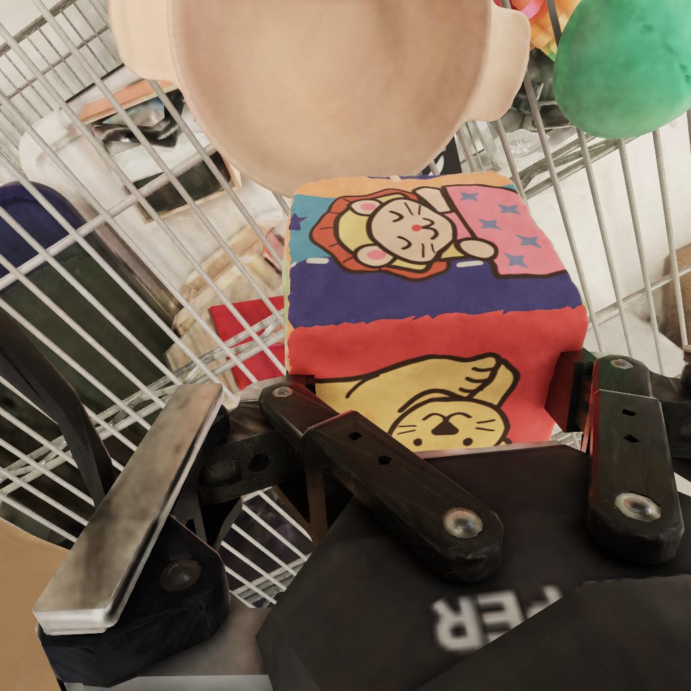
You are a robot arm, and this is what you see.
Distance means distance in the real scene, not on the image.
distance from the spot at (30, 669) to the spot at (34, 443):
46 cm
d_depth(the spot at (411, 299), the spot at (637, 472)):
5 cm
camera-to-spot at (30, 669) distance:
35 cm
